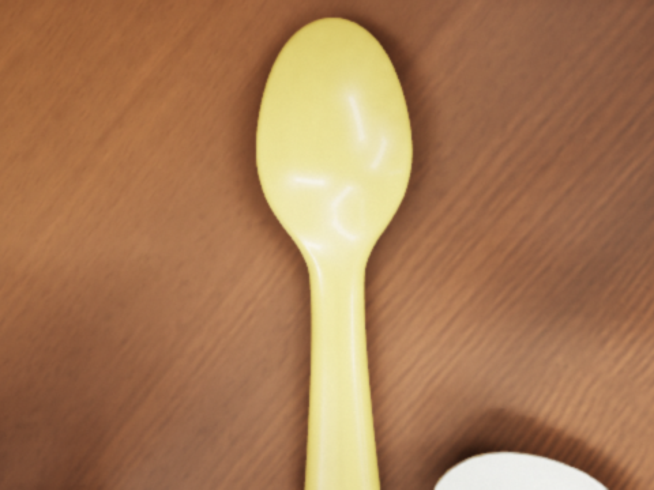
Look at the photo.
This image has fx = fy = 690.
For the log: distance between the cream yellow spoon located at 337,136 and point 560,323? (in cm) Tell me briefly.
Approximately 6.8 centimetres.
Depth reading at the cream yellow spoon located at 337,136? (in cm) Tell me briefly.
It's roughly 14.2 centimetres from the lens.
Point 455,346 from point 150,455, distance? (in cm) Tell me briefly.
About 7.5 centimetres.
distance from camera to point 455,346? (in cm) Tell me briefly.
Point 455,346 sits about 15.9 centimetres away.
